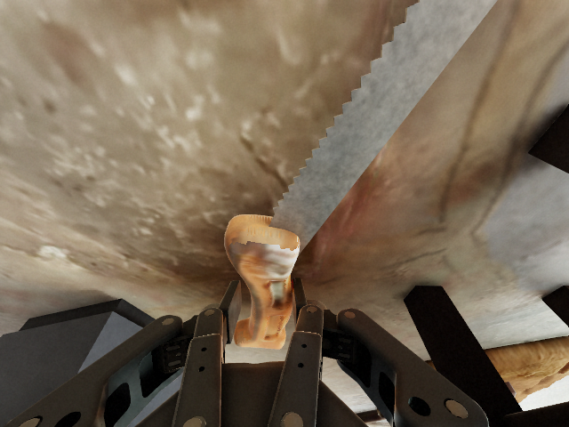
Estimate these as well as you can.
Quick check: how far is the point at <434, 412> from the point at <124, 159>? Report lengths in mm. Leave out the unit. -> 167
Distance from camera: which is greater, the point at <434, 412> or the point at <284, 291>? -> point at <284, 291>
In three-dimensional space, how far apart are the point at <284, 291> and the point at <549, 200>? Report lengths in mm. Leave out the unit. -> 192
